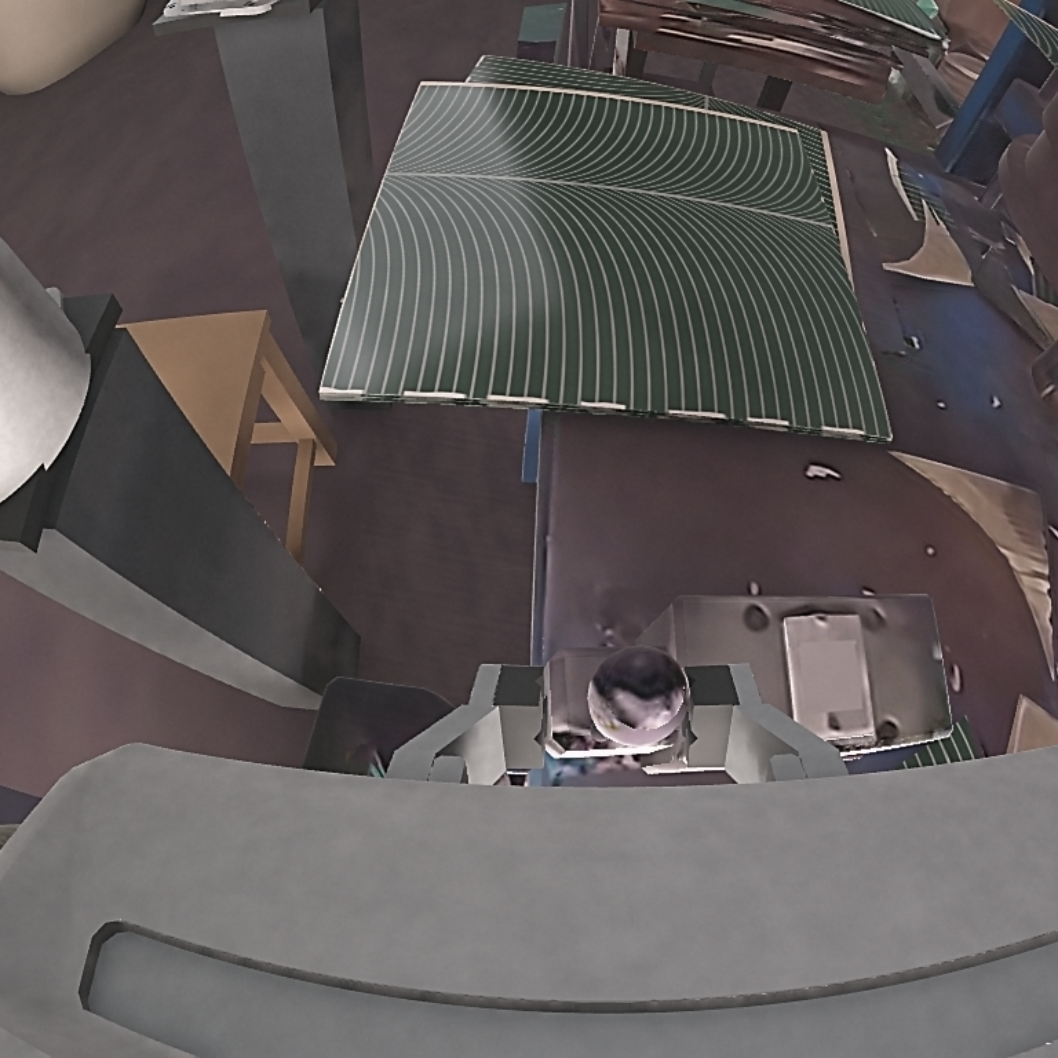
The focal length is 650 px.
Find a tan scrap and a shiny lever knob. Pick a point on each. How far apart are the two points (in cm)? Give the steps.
Tan scrap: pixel (1020, 521), depth: about 40.6 cm
Shiny lever knob: pixel (642, 714), depth: about 12.1 cm
Difference across the image: about 29.8 cm
Depth difference = 40.6 - 12.1 = 28.5 cm
Straight-line distance = sqrt(difference across the image^2 + depth difference^2) = sqrt(29.8^2 + 28.5^2) = 41.2 cm
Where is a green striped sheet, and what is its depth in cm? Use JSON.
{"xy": [620, 261], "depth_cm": 42.3}
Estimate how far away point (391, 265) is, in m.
0.39
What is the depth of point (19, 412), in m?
0.24
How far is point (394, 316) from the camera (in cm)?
37.7
